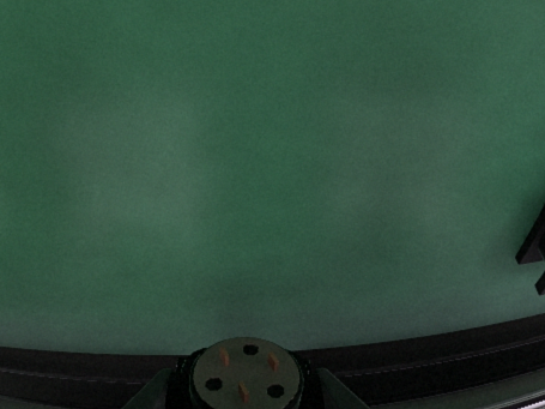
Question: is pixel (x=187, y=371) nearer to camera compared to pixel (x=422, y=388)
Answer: Yes

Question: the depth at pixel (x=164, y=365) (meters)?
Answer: Approximately 0.155 m.

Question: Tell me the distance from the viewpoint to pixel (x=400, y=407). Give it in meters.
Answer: Maybe 0.138 m.

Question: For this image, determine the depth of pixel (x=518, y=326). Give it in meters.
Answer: Estimated at 0.159 m.

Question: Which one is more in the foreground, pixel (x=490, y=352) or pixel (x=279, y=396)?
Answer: Pixel (x=279, y=396) is nearer.

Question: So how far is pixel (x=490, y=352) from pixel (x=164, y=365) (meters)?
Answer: Roughly 0.152 m in a straight line.

